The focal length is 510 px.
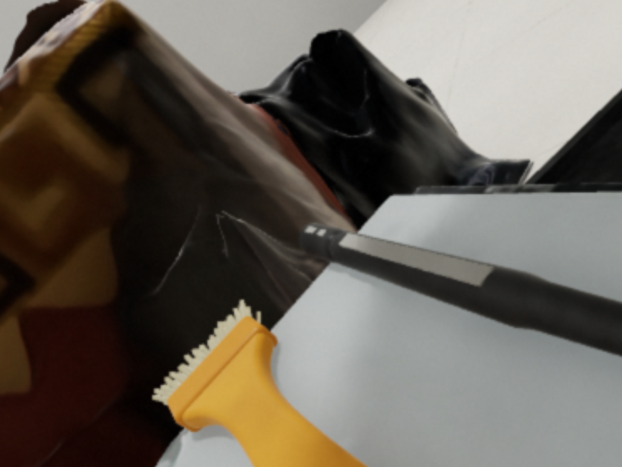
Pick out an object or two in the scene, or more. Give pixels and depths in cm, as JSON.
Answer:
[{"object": "black precision screwdriver", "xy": [505, 288], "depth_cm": 7.6}]

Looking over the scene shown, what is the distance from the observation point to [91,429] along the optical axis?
0.967 ft

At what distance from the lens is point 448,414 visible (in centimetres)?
7.6

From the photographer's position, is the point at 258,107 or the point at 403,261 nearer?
the point at 403,261

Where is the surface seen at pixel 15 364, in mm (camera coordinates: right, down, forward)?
(-145, 70, 291)

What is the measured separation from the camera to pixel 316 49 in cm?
45.9

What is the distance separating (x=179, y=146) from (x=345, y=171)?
15.7 centimetres

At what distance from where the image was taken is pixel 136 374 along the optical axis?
0.995ft

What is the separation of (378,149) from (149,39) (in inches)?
7.72

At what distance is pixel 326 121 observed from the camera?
460mm

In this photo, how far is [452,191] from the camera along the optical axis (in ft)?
0.46

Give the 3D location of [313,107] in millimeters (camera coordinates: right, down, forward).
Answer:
(9, -97, 449)

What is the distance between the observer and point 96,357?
0.30m

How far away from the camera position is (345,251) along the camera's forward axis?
13.1cm

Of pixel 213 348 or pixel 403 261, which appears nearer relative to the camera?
pixel 403 261

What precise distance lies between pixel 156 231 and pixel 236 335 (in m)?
0.17

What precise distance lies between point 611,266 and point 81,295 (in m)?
0.27
